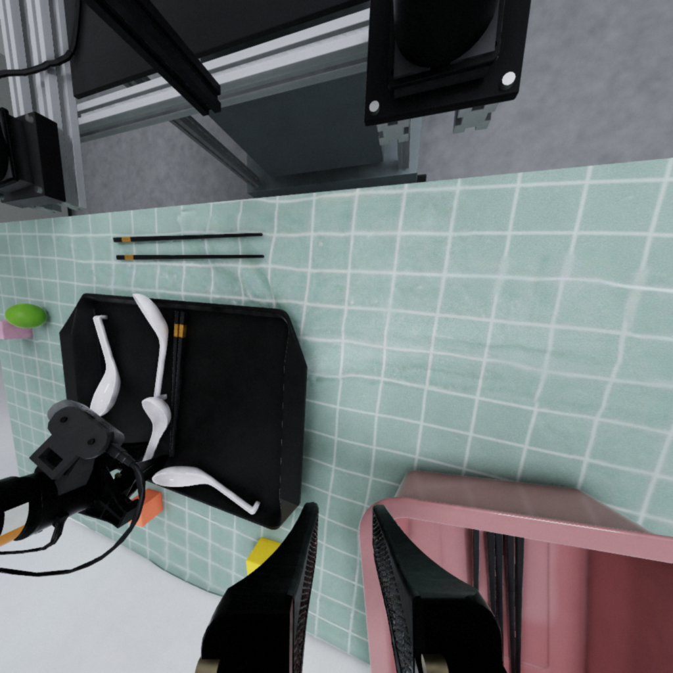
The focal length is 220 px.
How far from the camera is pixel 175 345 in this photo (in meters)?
0.315

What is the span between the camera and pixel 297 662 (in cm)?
7.5

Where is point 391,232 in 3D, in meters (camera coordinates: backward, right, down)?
(-0.224, 0.055, -0.103)

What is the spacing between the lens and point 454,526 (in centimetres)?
23.7

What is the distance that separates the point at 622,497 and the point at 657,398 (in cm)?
9.2

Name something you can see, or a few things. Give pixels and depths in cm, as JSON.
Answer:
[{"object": "white spoon", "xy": [104, 392], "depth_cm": 36.0}]

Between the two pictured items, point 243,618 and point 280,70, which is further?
point 280,70

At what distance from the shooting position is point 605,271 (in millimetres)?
181

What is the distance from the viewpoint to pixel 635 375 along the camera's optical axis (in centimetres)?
18.3

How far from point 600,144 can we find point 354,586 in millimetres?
1311

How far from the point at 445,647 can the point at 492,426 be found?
7.70 inches

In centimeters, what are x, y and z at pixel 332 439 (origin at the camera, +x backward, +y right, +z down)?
(-27.0, -0.5, 12.4)

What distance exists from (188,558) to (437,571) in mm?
496

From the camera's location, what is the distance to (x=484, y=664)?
0.064 metres

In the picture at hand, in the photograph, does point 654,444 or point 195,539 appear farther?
point 195,539

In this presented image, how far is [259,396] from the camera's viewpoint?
0.291m

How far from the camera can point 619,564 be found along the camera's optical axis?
0.181m

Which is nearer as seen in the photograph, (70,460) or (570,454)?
(570,454)
